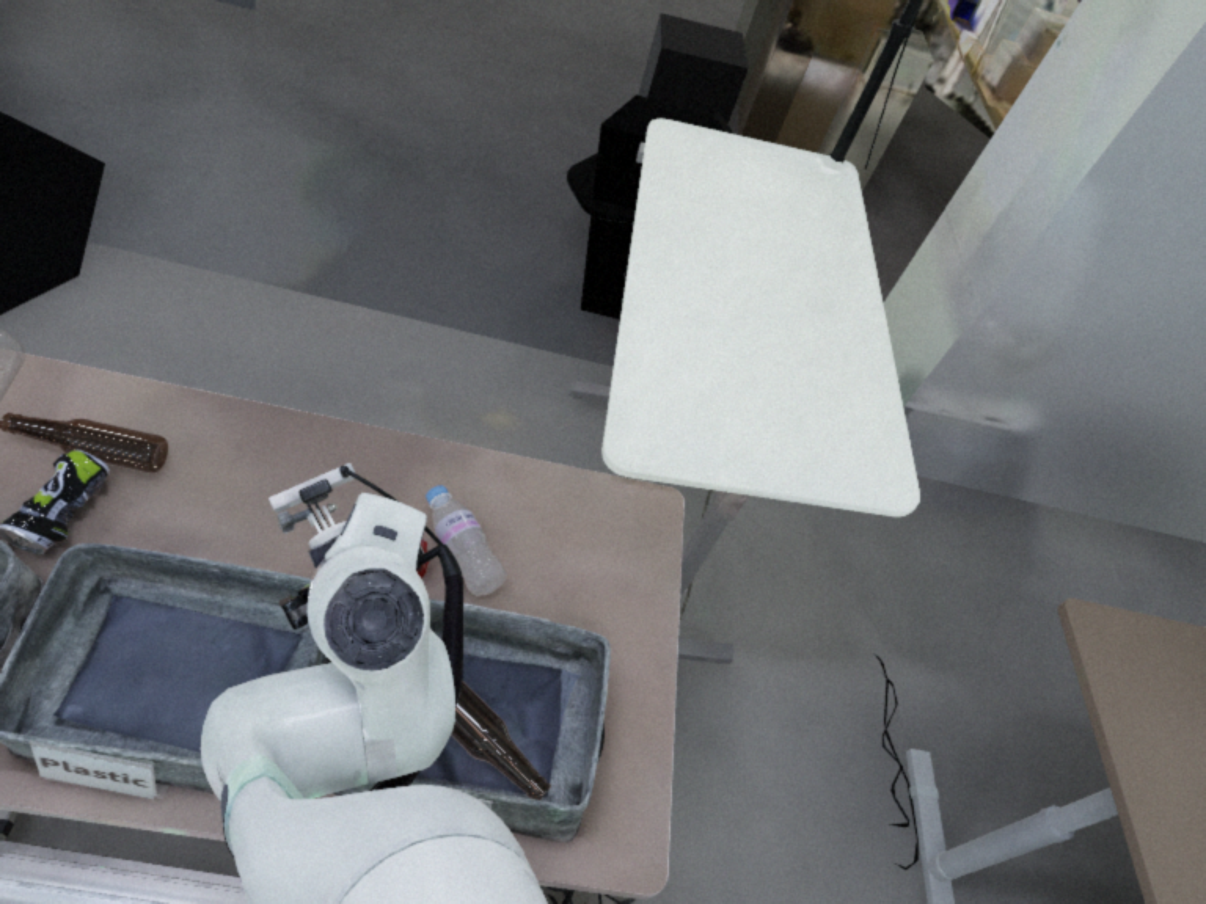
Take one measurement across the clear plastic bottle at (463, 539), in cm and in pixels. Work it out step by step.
Real span ≈ 15.7 cm
Opposite edges: (438, 495), (493, 591)
Span in the image = √((493 - 438)² + (591 - 495)²) = 111 px
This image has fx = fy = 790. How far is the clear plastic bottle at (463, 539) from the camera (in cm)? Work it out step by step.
Depth = focal length × real span / span in the image = 790 × 15.7 / 111 = 111.7 cm
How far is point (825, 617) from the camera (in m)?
2.21
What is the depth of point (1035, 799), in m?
2.01
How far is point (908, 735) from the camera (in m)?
2.04
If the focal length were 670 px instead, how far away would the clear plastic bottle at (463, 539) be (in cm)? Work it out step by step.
Depth = focal length × real span / span in the image = 670 × 15.7 / 111 = 94.8 cm
